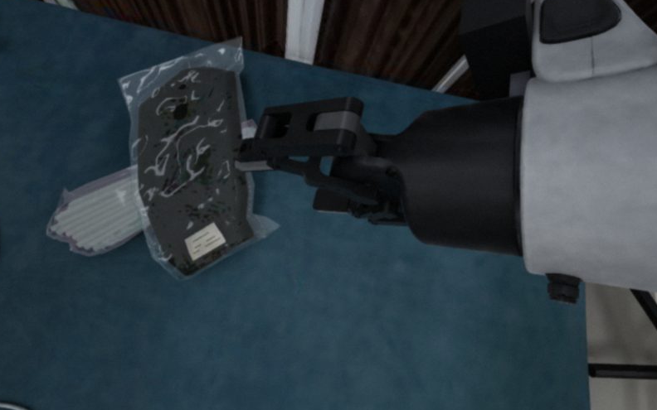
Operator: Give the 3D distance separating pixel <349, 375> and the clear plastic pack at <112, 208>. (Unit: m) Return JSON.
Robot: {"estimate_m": 0.32}
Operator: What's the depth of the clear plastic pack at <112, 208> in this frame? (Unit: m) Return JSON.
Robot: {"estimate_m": 0.31}
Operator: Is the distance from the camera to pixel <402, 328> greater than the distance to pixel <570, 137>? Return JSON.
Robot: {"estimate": true}
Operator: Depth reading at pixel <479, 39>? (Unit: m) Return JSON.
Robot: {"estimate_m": 0.14}
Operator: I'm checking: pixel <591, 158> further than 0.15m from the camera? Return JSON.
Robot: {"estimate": false}
